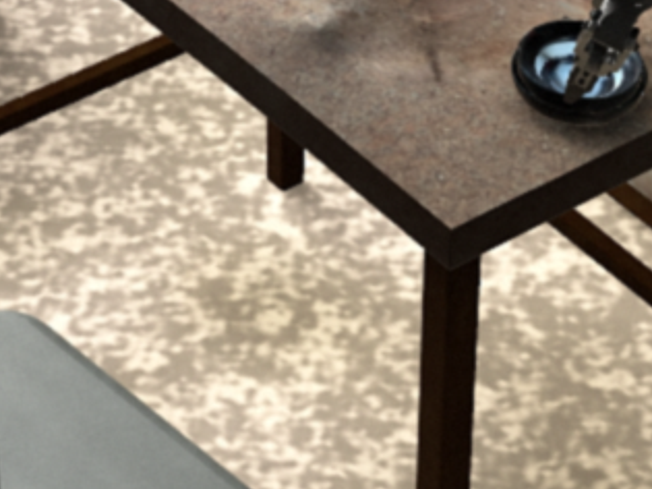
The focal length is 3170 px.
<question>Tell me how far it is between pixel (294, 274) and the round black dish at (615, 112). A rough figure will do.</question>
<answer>About 1.2 meters.</answer>
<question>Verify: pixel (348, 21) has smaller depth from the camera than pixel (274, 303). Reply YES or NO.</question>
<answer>YES</answer>
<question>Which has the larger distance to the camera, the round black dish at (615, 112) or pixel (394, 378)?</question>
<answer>The farther one is pixel (394, 378).</answer>
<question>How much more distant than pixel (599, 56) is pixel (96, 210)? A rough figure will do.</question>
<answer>Something like 1.3 meters.</answer>
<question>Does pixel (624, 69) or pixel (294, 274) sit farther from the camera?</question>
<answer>I think pixel (294, 274).</answer>
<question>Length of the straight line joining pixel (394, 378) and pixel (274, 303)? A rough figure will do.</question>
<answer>~0.2 meters</answer>
